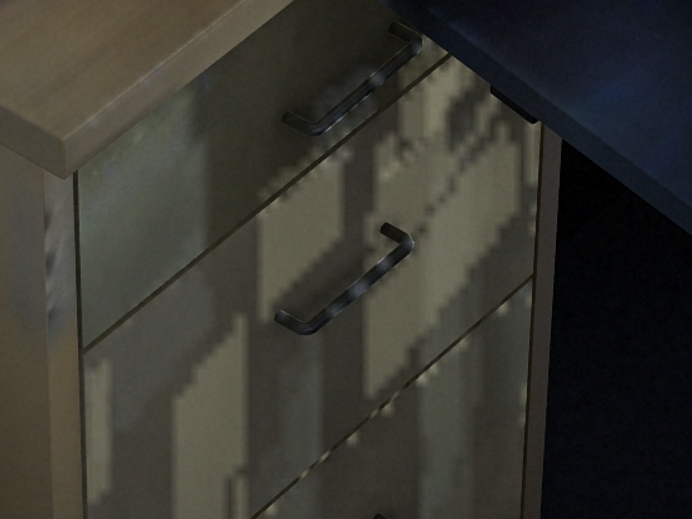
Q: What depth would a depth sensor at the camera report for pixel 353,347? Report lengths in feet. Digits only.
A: 10.3
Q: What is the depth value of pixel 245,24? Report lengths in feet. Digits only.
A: 9.3
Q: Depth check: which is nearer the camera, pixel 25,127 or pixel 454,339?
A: pixel 25,127
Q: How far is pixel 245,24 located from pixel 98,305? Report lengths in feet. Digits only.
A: 0.6
